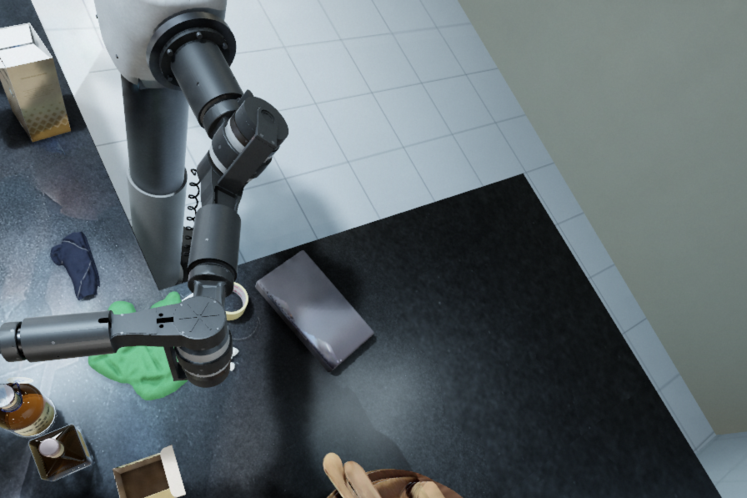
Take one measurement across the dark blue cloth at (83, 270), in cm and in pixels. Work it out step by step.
Real size ≈ 15.3 cm
Edges: (63, 239), (96, 290)
Apparent size = √((96 − 63)² + (290 − 239)²) = 61 px
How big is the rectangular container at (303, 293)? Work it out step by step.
Real size ≈ 31.4 cm
Edges: (278, 267), (351, 353)
Apparent size = √((351 − 278)² + (353 − 267)²) = 113 px
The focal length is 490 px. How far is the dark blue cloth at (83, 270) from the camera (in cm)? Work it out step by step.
Distance = focal length × real size ÷ apparent size = 490 × 15.3 ÷ 61 = 122.9 cm
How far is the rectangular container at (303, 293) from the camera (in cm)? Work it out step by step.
Distance = focal length × real size ÷ apparent size = 490 × 31.4 ÷ 113 = 136.2 cm
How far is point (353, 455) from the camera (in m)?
1.315
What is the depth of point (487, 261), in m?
1.700
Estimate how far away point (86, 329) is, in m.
0.644
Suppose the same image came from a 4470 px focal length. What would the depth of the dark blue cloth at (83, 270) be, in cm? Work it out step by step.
Distance = focal length × real size ÷ apparent size = 4470 × 15.3 ÷ 61 = 1121.2 cm
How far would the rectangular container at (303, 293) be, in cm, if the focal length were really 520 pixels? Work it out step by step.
Distance = focal length × real size ÷ apparent size = 520 × 31.4 ÷ 113 = 144.5 cm
